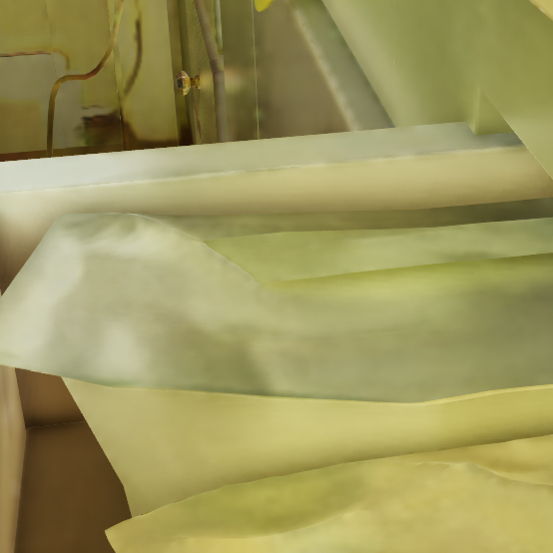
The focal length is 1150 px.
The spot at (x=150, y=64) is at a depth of 2.240 meters.
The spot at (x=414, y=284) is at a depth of 0.278 meters.
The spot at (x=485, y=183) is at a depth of 0.321 meters.
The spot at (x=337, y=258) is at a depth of 0.277 meters.
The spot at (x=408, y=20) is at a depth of 0.391 meters.
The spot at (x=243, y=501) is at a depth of 0.235 meters.
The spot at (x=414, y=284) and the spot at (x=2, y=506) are 0.116 meters apart.
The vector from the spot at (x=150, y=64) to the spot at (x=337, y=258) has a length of 2.022 meters.
